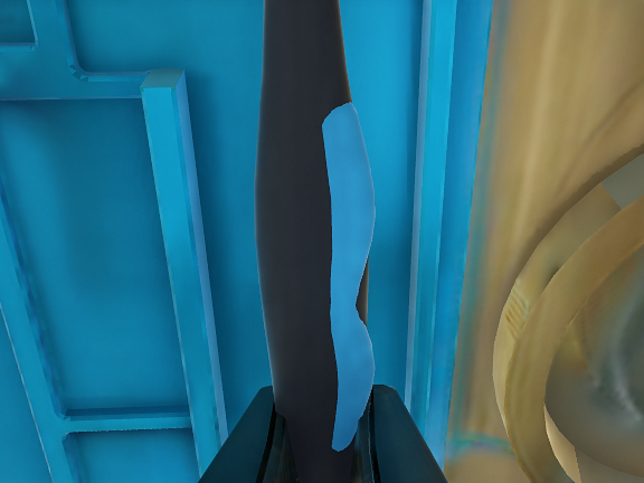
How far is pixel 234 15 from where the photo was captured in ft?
0.384

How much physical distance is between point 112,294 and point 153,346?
14mm

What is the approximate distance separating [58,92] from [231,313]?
53mm

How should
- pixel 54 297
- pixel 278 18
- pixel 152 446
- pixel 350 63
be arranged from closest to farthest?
pixel 278 18, pixel 350 63, pixel 54 297, pixel 152 446

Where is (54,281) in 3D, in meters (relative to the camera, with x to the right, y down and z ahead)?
(-0.051, 0.008, 0.142)

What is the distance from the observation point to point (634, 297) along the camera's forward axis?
14.8 cm

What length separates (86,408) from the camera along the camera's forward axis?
0.158 m

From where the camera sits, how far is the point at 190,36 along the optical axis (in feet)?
0.389

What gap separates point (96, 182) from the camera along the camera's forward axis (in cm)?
13.2

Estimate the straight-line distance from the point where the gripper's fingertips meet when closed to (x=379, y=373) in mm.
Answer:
58

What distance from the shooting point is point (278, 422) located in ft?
0.281

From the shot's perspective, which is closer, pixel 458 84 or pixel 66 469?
pixel 458 84

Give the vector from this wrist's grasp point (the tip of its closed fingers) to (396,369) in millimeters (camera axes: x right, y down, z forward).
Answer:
(16, 2, 56)

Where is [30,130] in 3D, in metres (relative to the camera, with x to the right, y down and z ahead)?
(-0.050, -0.019, 0.126)

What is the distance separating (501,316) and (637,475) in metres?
0.063

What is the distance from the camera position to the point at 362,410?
0.086 m

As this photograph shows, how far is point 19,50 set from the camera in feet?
0.384

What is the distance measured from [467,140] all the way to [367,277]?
58 mm

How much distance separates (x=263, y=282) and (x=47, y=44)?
0.210 feet

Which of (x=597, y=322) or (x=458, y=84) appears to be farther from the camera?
(x=597, y=322)

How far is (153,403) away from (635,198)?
0.347 feet

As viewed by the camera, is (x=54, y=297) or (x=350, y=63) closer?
(x=350, y=63)

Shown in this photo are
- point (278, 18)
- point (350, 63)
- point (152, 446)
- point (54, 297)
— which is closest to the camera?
point (278, 18)

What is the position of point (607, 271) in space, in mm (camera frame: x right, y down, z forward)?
(52, 5, 130)

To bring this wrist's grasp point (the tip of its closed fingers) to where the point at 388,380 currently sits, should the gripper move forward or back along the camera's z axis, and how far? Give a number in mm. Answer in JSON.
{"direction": "forward", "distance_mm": 58}

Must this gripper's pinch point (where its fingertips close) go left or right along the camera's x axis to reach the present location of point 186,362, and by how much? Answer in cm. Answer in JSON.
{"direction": "left", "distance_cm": 2.6}

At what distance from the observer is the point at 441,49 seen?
110 mm
